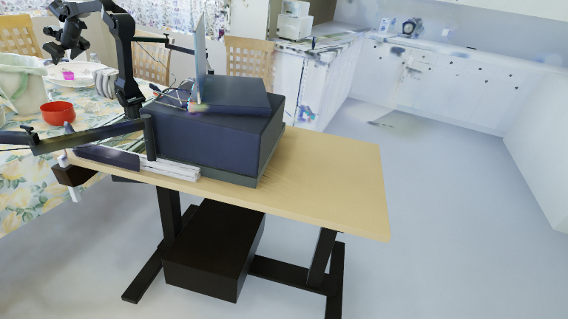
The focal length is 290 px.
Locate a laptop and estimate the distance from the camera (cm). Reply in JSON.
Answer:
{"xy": [216, 100], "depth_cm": 96.0}

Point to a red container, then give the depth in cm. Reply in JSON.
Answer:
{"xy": [59, 109], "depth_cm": 132.2}

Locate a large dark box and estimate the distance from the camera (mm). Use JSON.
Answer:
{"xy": [172, 137], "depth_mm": 944}

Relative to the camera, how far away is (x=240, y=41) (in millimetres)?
2387

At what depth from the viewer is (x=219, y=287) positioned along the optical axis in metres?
1.298

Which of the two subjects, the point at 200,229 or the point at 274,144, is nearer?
the point at 274,144

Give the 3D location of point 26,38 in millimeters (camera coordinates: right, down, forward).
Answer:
(-1887, -885, 2094)

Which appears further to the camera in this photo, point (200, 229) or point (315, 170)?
point (200, 229)

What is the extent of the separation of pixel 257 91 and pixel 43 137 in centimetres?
90.9

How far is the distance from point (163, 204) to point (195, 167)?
1.776ft

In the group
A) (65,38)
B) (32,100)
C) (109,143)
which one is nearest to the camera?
(109,143)

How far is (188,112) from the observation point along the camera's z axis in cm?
93.5

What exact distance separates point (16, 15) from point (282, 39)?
1.969 metres

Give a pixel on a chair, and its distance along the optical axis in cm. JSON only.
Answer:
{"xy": [18, 23], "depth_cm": 204.4}

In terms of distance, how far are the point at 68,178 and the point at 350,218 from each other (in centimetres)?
97.4

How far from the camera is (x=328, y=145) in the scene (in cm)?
129.8

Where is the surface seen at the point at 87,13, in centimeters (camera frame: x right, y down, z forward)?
(-73.3, -54.5, 106.8)

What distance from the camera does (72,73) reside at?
1681 mm

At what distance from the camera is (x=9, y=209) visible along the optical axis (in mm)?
1077

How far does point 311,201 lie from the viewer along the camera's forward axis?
3.149 ft

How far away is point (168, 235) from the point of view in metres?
1.511
